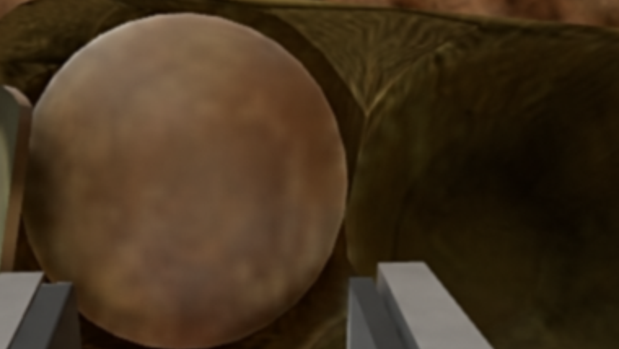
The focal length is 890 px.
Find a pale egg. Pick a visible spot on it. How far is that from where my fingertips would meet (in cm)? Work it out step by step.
Where the fingertips would meet: at (211, 339), depth ≈ 8.2 cm
Pale egg: at (145, 225), depth ≈ 9.2 cm
Ahead = object depth - fingertip depth = 9.2 - 8.2 = 1.0 cm
Right of the fingertips ≈ -0.7 cm
Down from the fingertips ≈ -1.1 cm
Straight-line distance = sqrt(ahead^2 + right^2 + down^2) = sqrt(1.0^2 + (-0.7)^2 + (-1.1)^2) = 1.6 cm
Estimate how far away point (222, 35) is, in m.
0.098
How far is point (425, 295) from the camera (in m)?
0.073
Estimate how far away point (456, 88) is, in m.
0.130
